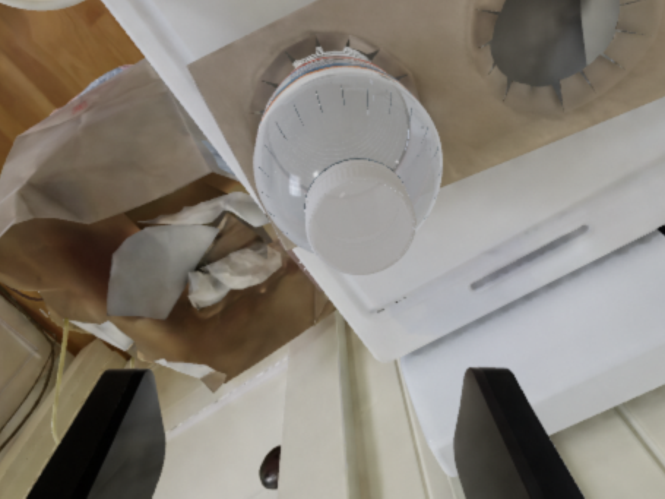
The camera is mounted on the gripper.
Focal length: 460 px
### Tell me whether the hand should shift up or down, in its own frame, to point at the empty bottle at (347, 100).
up

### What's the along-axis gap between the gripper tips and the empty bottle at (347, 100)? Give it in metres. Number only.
0.071

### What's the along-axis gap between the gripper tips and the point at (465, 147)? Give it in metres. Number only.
0.161

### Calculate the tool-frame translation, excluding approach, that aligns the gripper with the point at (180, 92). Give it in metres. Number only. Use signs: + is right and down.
[-0.083, -0.017]

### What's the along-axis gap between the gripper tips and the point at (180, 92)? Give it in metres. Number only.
0.240

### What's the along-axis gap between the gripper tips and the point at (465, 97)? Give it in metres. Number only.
0.160

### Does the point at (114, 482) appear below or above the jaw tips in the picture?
below

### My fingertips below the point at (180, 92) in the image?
yes

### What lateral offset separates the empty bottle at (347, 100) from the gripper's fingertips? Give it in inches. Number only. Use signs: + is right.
0.4

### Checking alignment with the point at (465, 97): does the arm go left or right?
right

